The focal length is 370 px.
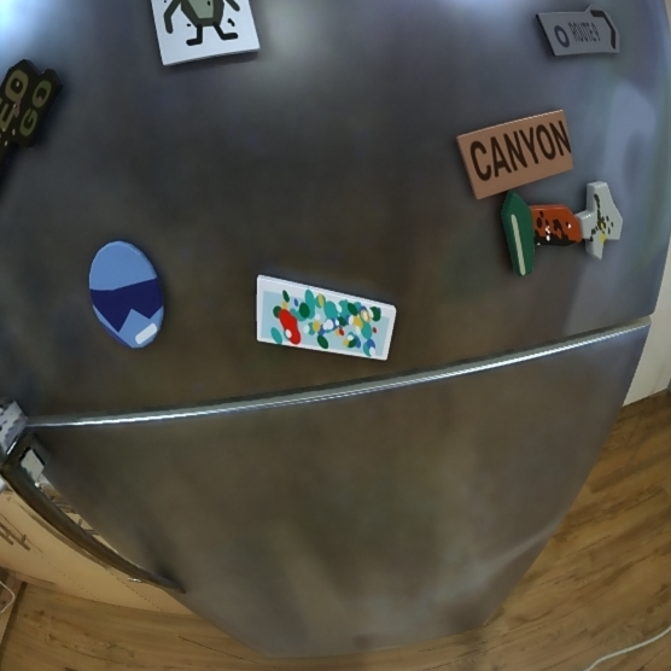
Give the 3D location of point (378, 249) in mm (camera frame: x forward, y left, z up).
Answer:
(223, -27, 53)

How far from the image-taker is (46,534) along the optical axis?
661 millimetres

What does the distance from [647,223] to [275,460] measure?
1.287ft

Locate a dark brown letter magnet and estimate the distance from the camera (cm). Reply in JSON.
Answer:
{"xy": [33, 88], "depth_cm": 13.3}

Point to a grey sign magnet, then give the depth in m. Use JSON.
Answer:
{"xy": [590, 23], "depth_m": 0.141}

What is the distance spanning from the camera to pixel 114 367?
250 mm

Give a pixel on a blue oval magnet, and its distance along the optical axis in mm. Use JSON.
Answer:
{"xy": [123, 303], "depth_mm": 218}

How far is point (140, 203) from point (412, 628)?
3.358 feet

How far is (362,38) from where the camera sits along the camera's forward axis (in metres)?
0.156

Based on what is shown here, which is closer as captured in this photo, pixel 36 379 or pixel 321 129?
pixel 321 129

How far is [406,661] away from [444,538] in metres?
0.881

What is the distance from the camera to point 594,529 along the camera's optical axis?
1.077m

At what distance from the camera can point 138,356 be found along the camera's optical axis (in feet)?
0.810

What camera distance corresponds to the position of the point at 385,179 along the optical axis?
0.658 feet

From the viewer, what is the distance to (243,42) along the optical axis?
148mm

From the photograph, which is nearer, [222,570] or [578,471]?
[578,471]

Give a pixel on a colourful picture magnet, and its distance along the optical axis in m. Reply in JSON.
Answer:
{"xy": [368, 333], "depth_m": 0.245}

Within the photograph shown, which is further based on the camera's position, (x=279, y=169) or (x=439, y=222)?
(x=439, y=222)

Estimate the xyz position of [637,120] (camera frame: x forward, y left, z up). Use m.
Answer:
(0.181, -0.237, 0.164)

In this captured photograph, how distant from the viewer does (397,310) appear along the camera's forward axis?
0.808 feet

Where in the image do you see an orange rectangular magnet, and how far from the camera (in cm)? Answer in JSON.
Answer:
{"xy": [534, 147], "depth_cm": 19.0}

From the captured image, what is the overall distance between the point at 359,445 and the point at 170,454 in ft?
0.565
